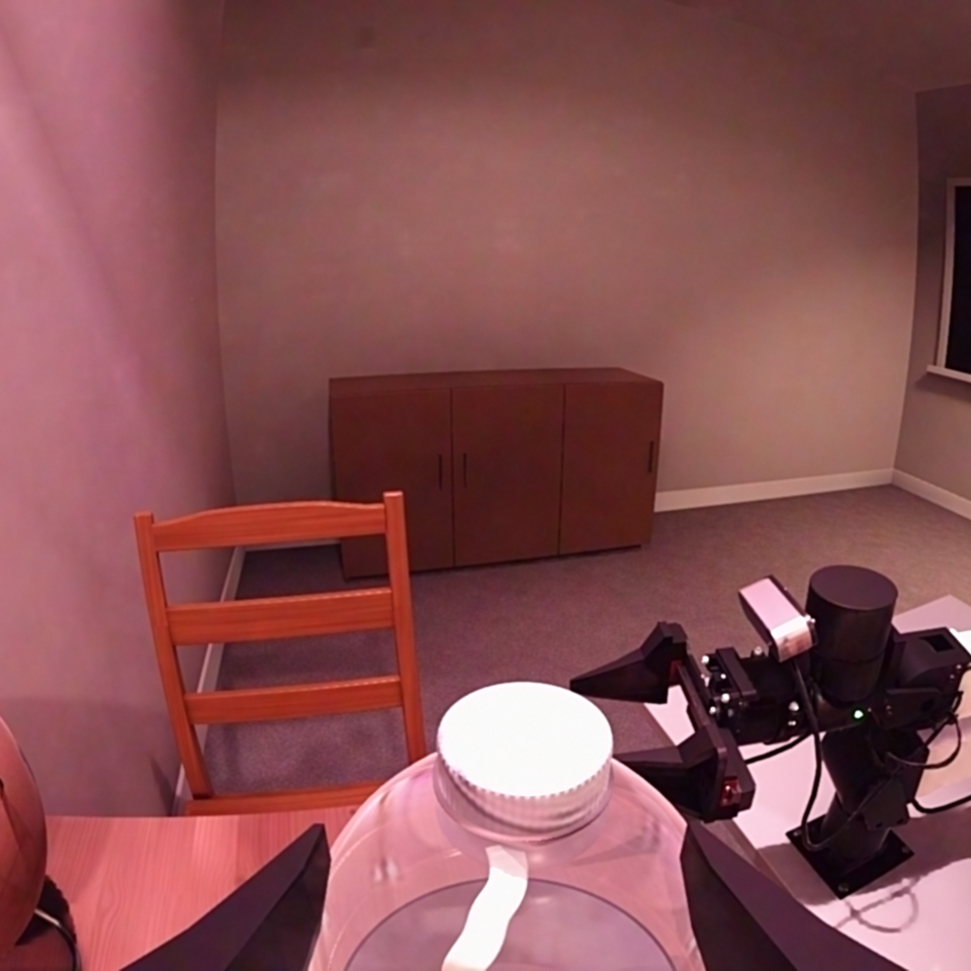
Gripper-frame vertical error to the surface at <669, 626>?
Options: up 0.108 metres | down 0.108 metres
down 0.108 metres
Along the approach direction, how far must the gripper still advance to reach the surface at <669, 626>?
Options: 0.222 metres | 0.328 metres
0.328 metres
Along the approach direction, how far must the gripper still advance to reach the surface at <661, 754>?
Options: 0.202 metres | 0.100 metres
0.202 metres
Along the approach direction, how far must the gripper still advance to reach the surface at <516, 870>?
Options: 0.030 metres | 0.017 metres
0.017 metres
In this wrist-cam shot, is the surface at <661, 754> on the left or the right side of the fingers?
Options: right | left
right
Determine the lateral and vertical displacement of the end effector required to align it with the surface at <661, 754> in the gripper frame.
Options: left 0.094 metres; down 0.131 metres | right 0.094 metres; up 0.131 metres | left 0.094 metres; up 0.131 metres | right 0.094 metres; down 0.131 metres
right 0.094 metres; down 0.131 metres
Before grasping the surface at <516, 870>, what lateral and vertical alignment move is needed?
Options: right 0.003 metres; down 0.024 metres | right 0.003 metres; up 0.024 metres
right 0.003 metres; down 0.024 metres
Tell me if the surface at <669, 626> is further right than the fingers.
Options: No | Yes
Yes
